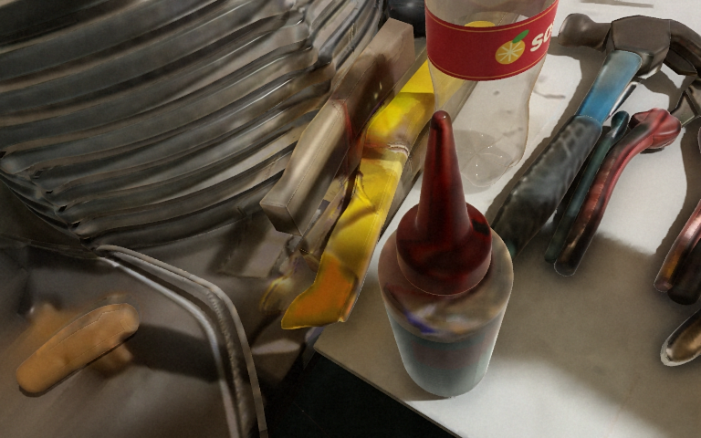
How far is the long yellow strip near column 355, row 240 from where the picture was taken (meters)? Reply in plain English.
The range from the camera to the long yellow strip near column 355, row 240 is 0.217 metres.

Depth estimate for the surface at column 131, row 228, please. I need it in meters. Reply in plain English.
From where the picture was taken, the surface at column 131, row 228 is about 0.290 metres away.

If I'm looking through this camera, how far away is the surface at column 420, row 207 (meters)? Reply in plain English.
The surface at column 420, row 207 sits 0.100 metres from the camera.

Which is closer to the camera if you compare the surface at column 684, row 65 and the surface at column 32, row 49? Reply in plain English.
Checking the surface at column 684, row 65 against the surface at column 32, row 49, the one with less depth is the surface at column 32, row 49.

